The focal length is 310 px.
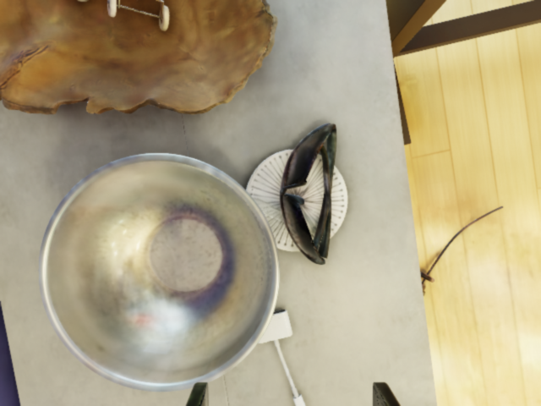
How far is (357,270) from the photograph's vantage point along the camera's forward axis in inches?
12.85

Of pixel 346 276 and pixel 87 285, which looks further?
pixel 346 276

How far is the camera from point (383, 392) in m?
0.15

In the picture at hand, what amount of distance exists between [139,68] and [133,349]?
10.37 inches

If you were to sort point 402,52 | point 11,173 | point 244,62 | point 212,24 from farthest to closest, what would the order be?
point 402,52 > point 11,173 > point 212,24 > point 244,62

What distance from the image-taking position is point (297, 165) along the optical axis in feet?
0.94

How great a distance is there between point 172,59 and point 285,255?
0.732 feet

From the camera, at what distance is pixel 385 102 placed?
1.041 ft

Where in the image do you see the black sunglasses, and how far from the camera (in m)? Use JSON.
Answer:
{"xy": [303, 238], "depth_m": 0.287}

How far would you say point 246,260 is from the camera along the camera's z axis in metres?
0.31

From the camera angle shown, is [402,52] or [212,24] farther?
[402,52]

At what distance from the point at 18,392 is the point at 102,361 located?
165 mm

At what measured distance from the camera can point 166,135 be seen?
32.0 cm

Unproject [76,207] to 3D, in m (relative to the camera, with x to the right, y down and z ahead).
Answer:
(-0.162, 0.004, 0.260)

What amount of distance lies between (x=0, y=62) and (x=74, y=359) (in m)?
0.30

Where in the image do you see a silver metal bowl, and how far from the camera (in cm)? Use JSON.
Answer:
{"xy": [154, 234], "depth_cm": 32.4}

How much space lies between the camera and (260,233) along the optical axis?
10.78 inches

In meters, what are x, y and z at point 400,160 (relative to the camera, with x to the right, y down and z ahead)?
(0.134, -0.044, 0.320)

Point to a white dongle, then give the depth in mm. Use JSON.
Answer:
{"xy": [273, 329], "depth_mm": 321}

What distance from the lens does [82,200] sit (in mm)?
260
